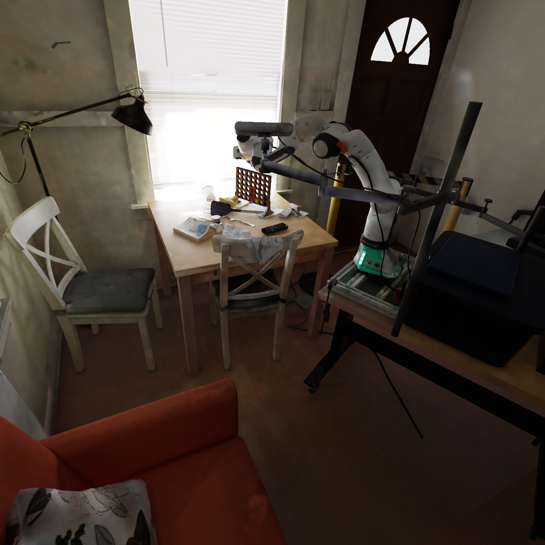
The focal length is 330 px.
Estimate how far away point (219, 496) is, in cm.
101.0
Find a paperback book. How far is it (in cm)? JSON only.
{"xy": [187, 227], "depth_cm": 182.0}
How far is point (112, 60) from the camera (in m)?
1.750
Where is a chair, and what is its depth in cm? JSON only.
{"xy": [124, 291], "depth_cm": 176.4}
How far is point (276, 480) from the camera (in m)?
1.482
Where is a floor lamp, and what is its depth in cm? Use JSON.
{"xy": [128, 112], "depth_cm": 163.6}
